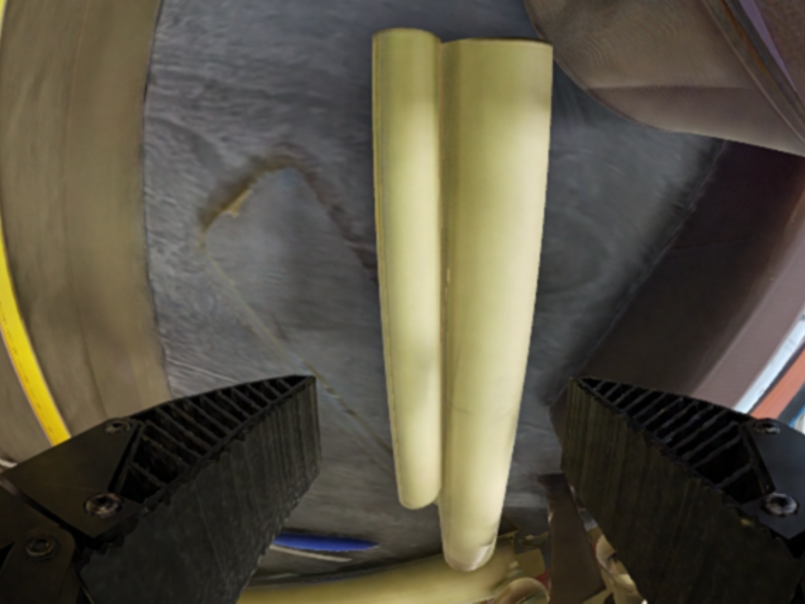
the blue pen above/below tool axis (wrist cam): down 11.4 centimetres
fingertip-to-point x=642, y=350 displacement: right 6.7 centimetres, then up 1.2 centimetres, then forward 2.2 centimetres
the blue pen left/right from fingers: left 7.1 centimetres
end effector to the blue pen axial: 7.8 centimetres
fingertip-to-point x=464, y=446 lateral offset: right 0.7 centimetres
point x=460, y=493 distance from fingertips: 5.9 centimetres
